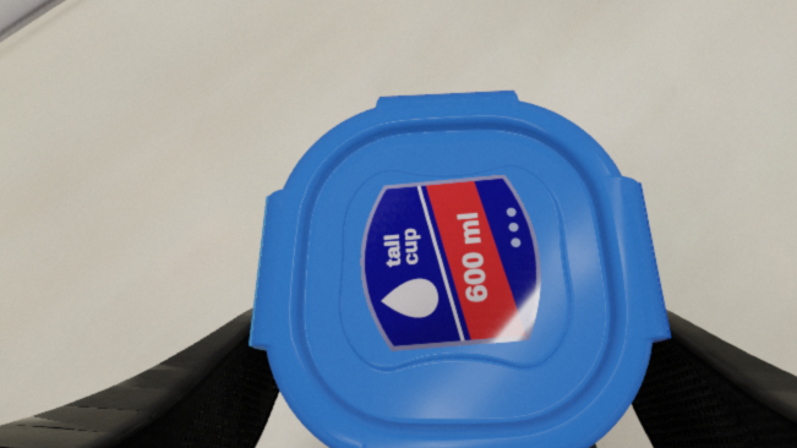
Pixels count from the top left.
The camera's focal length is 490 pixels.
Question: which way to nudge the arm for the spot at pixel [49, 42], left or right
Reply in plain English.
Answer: From what I can see, left.

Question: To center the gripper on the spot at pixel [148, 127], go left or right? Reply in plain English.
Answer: Pretty sure it's left.

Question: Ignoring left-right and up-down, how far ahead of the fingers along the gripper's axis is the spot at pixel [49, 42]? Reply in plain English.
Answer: 25.2 cm.

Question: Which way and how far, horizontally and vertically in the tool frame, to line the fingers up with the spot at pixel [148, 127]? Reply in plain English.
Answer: The gripper should go 19.2 cm to the left and 1.8 cm up.

